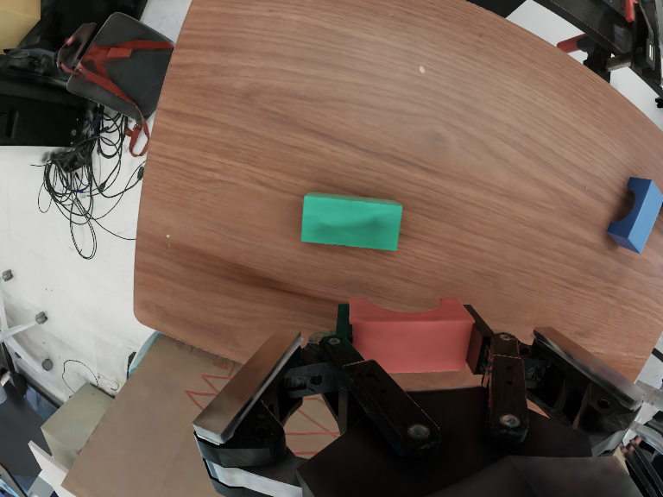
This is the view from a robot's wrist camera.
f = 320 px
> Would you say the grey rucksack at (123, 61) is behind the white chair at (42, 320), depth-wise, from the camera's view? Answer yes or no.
no
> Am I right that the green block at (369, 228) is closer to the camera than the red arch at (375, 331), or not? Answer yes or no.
no
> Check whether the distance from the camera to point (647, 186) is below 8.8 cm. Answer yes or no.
no
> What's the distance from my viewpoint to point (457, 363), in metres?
0.140 m
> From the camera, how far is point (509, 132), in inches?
7.7 in
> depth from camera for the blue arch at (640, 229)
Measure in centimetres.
17.4 cm
